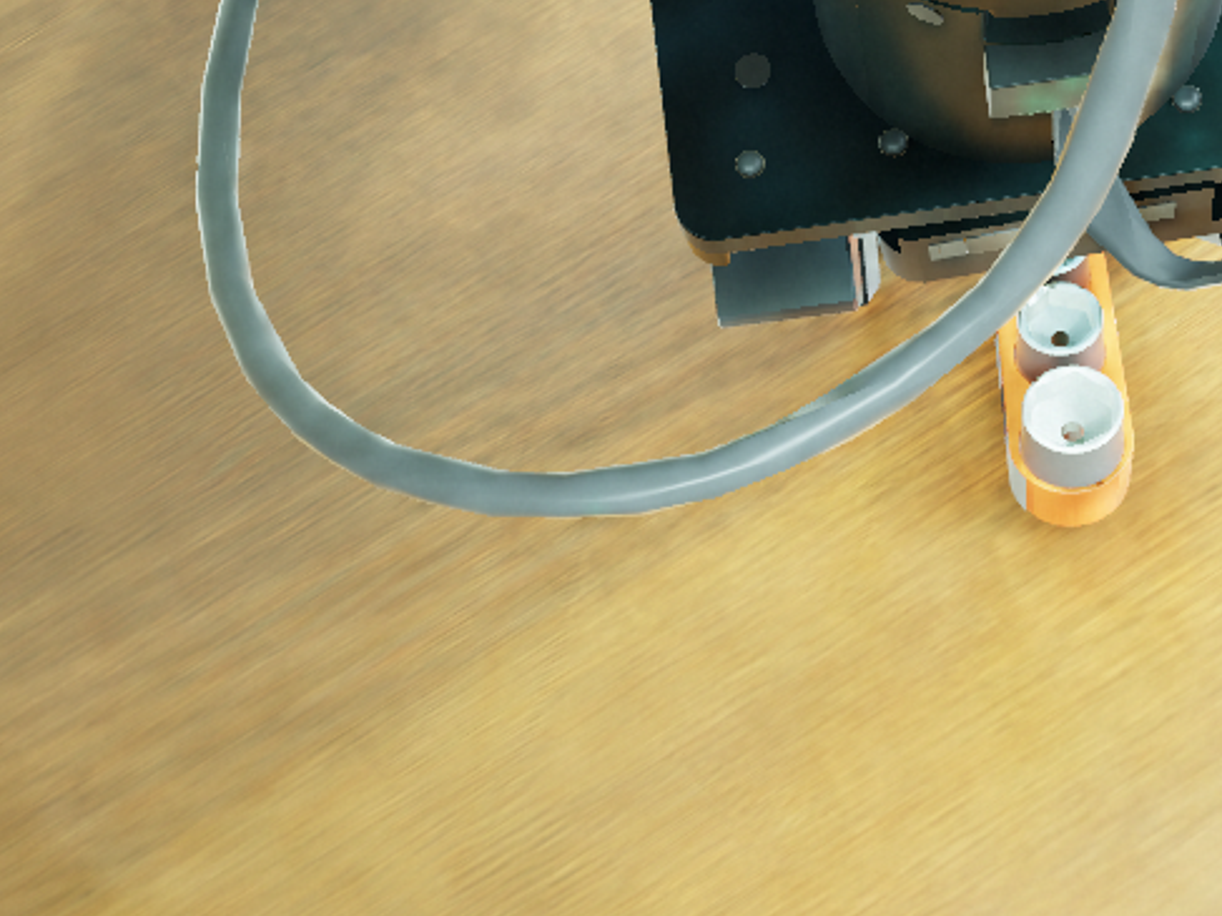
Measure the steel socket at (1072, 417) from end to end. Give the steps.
Real size ~ 1.9 cm
Endpoints: (1072, 366), (1072, 486)
Size in pixels = 486 - 366 = 120 px
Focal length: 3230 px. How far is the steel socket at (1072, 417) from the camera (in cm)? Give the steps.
Depth = focal length * real size / size in pixels = 3230 * 1.9 / 120 = 51.1 cm
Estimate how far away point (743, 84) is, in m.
0.447
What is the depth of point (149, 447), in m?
0.554
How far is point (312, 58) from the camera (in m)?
0.586
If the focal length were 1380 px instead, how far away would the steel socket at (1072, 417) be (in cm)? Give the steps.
Depth = focal length * real size / size in pixels = 1380 * 1.9 / 120 = 21.9 cm
